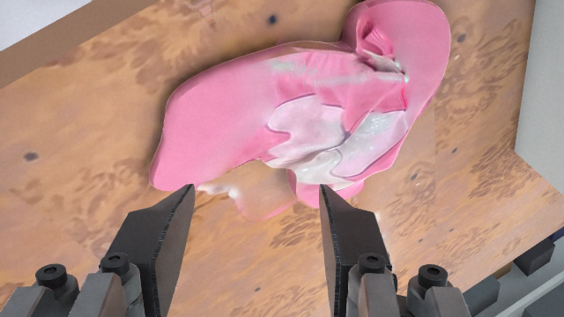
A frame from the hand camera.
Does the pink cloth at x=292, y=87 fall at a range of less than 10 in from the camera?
No
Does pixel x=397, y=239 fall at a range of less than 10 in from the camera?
No
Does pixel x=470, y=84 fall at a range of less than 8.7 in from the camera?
No
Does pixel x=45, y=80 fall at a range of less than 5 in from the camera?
No
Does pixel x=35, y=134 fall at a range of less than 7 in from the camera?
No
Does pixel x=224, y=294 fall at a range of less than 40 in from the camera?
Yes
